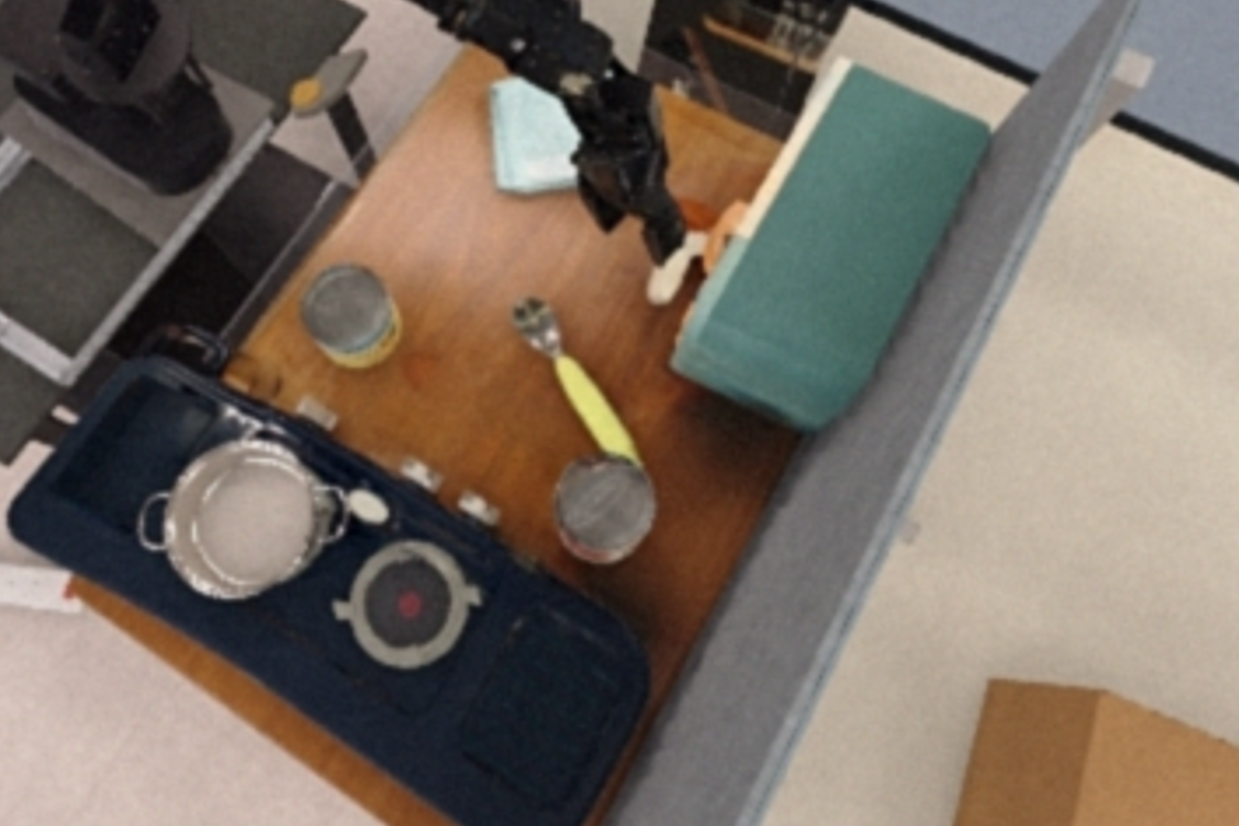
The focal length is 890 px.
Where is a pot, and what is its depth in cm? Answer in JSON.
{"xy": [218, 540], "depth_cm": 60.2}
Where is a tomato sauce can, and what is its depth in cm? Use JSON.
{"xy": [607, 512], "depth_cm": 57.3}
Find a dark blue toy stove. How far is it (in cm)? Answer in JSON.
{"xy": [435, 628], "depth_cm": 58.4}
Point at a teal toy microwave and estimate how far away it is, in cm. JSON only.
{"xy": [806, 341], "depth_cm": 53.6}
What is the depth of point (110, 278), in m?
0.777
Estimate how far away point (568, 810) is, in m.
0.545
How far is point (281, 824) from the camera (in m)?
1.195
